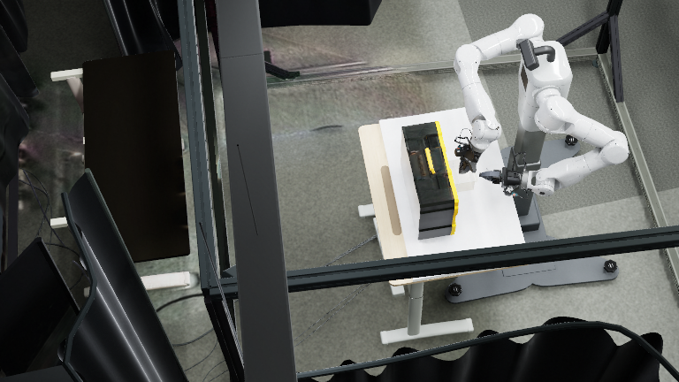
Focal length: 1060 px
The camera is separated from point 469,374 by 2.74 m.
Point 383,240 sits 4.50 m from the camera.
Point 598,377 is at a depth of 2.67 m.
The depth at point 587,332 is 2.56 m.
From point 327,308 to point 587,332 it is 2.68 m.
